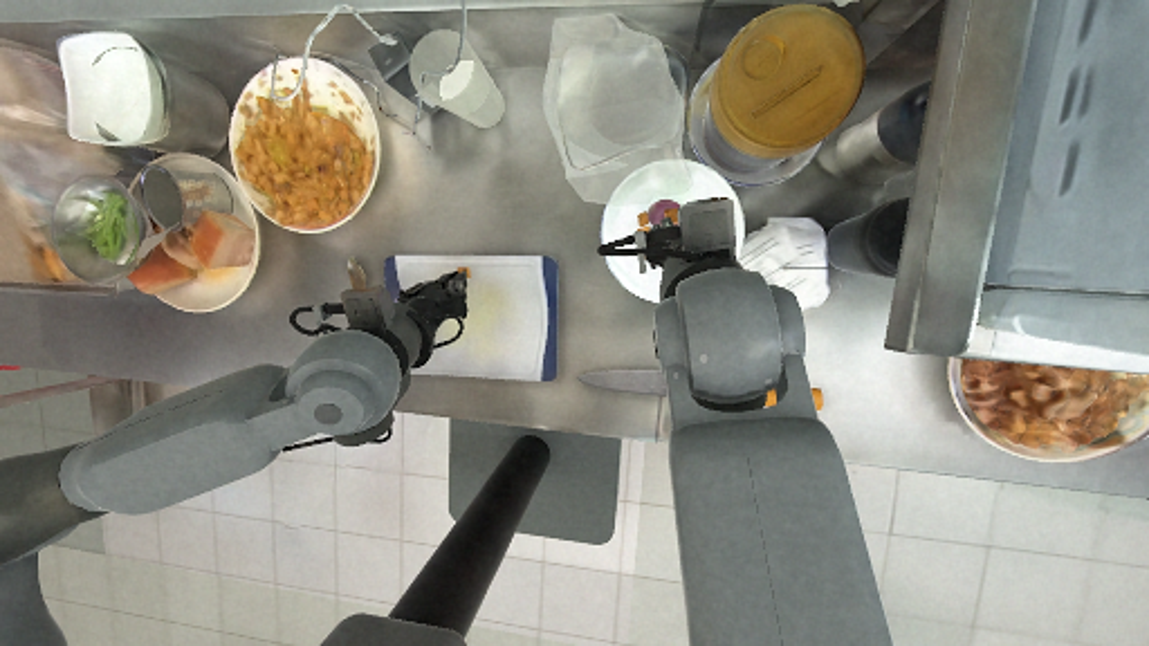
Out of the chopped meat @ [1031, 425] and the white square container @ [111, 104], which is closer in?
The chopped meat

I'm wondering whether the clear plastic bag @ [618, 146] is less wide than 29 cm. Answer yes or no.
Yes

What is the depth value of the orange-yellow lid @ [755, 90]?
44.9 cm

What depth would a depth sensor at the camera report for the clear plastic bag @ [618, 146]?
55.6 cm

